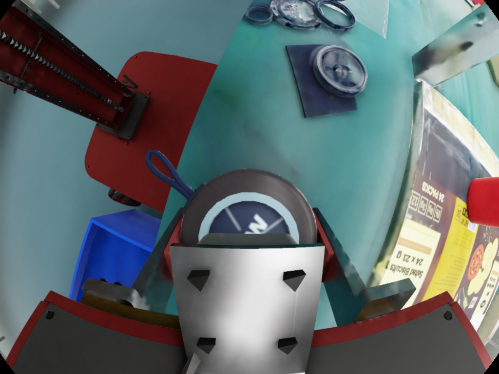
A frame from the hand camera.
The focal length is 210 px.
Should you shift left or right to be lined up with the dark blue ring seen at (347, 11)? right
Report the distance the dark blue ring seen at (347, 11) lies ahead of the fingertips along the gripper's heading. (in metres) 0.179 meters
